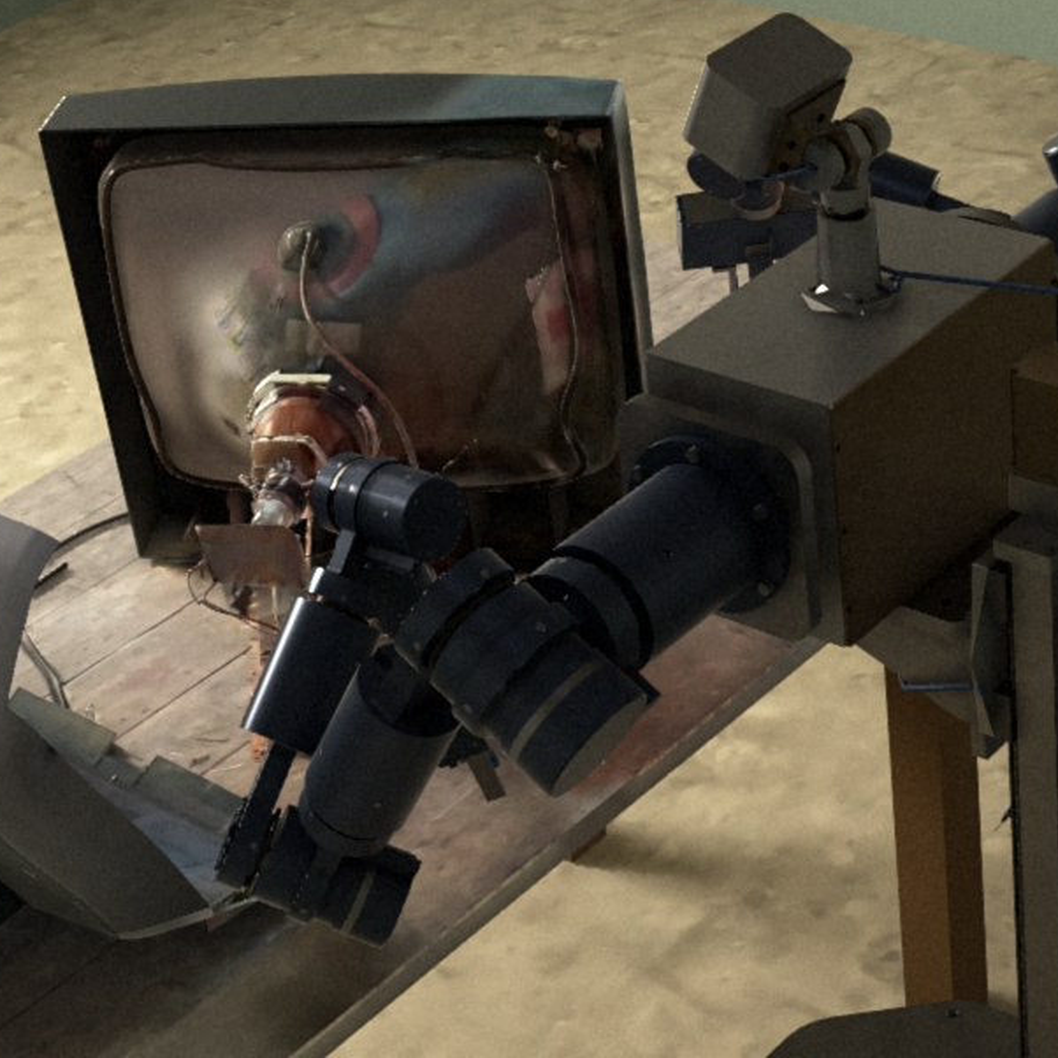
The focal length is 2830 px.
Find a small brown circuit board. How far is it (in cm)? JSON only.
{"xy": [280, 556], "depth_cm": 231.9}
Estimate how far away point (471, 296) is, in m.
2.457
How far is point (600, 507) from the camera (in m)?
2.753
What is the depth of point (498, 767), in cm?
235.1
